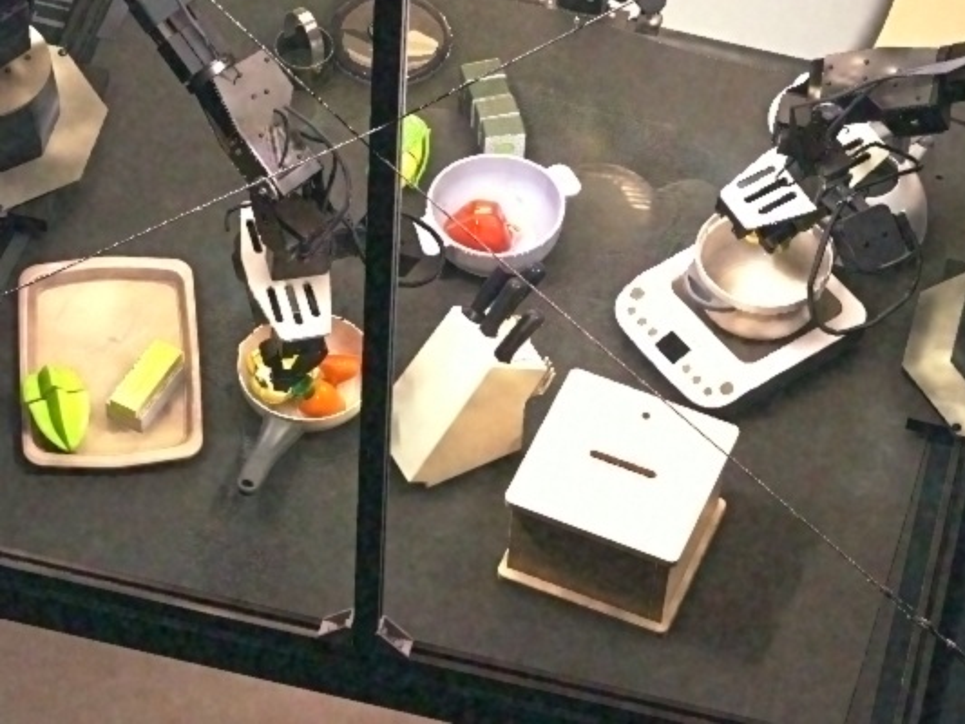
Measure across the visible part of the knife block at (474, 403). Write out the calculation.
Physical size ~ 10.9 cm
Endpoints: (398, 378), (522, 419)
Size in the image = sqrt((522 - 398)**2 + (419 - 378)**2) = 131 px
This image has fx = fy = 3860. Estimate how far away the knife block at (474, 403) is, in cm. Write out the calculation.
Distance = focal length * physical size / size in the image = 3860 * 10.9 / 131 = 321.2 cm
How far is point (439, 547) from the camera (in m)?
3.18
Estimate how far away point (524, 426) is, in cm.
326.7
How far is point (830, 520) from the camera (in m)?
3.23
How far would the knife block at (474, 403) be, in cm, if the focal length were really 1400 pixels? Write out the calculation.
Distance = focal length * physical size / size in the image = 1400 * 10.9 / 131 = 116.5 cm
